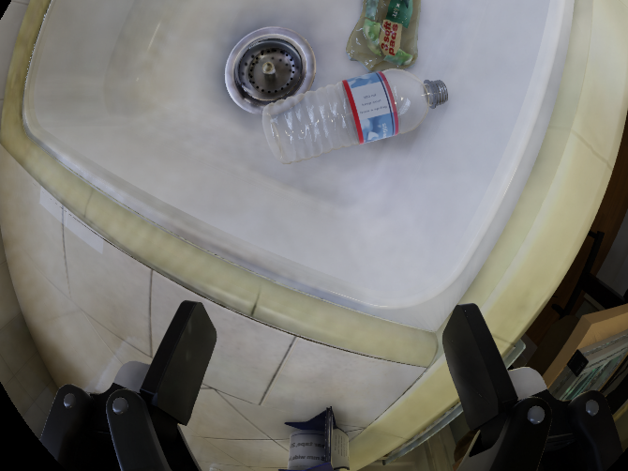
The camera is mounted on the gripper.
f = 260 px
Q1. Would the clear plastic container at (288, 140) make it through a 40 mm-wide passage? Format: JSON
A1. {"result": false}

Q2. How far is the clear plastic container at (288, 140) from where the picture was taken in mm? Format: JSON
A2. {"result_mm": 234}

